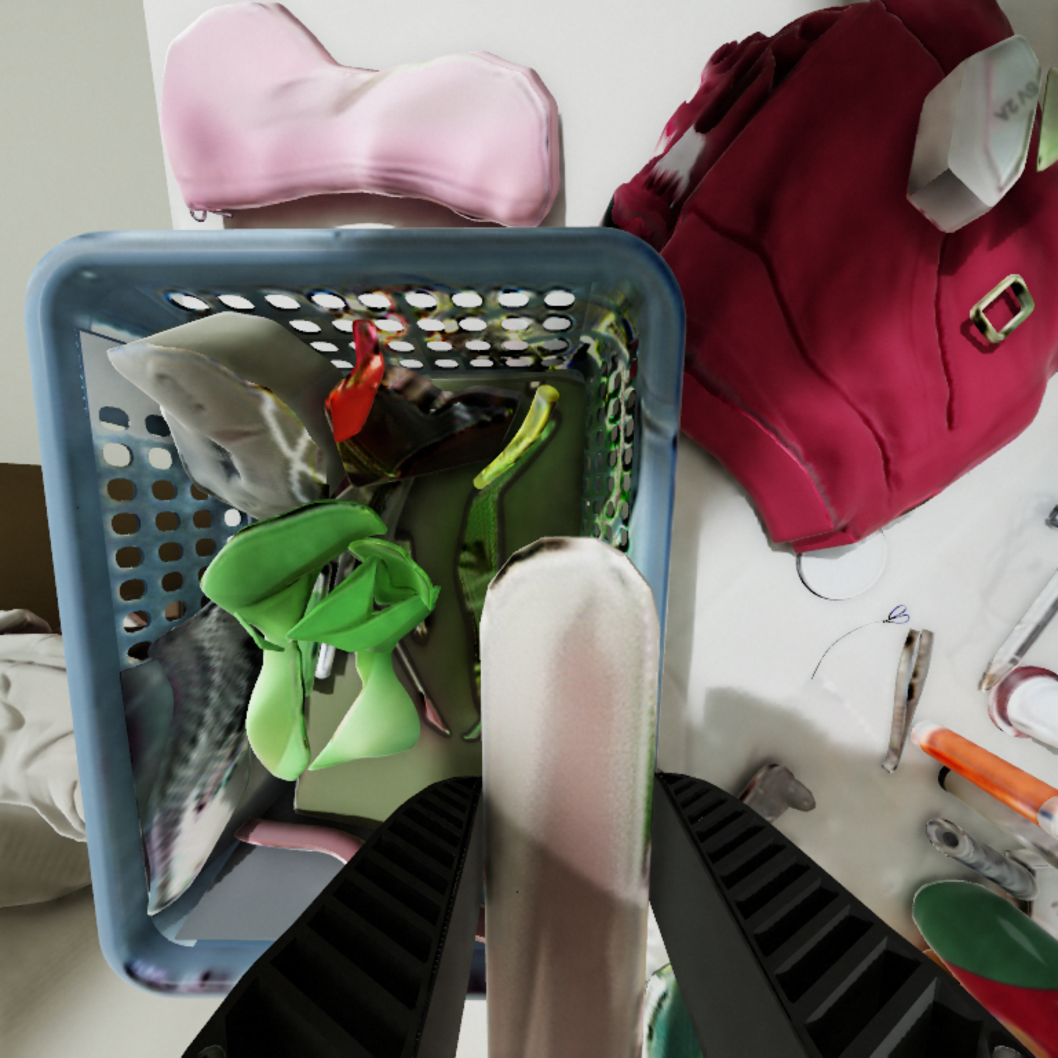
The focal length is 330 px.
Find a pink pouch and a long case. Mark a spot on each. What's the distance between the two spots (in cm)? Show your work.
Pink pouch: pixel (488, 116), depth ≈ 14.9 cm
Long case: pixel (588, 863), depth ≈ 6.3 cm
Gap across the image ≈ 25.2 cm
Depth gap = 14.9 - 6.3 = 8.6 cm
Total distance = √(gap across the image² + depth gap²) = √(25.2² + 8.6²) = 26.6 cm
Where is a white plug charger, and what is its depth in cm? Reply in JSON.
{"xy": [974, 104], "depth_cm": 11.8}
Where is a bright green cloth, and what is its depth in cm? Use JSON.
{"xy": [261, 554], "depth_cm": 12.9}
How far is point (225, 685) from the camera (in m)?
0.157
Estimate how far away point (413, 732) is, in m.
0.171
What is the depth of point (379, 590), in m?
0.147
